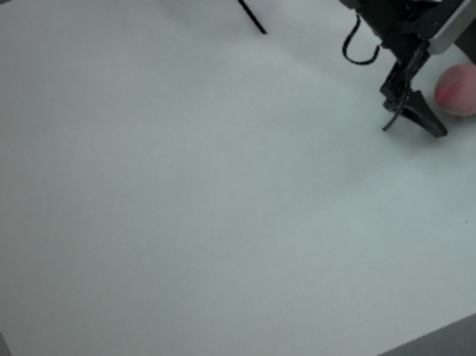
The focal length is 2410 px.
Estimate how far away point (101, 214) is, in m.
2.740
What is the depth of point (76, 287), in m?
2.688
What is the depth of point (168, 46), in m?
2.868
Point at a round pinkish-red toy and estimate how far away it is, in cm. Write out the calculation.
Pixel: (459, 88)
Edges: (461, 63), (461, 114)
Apparent span = 114 - 63 = 51 px
Physical span ≈ 6.0 cm
Depth = focal length · physical span / apparent span = 2410 · 6.0 / 51 = 283.5 cm
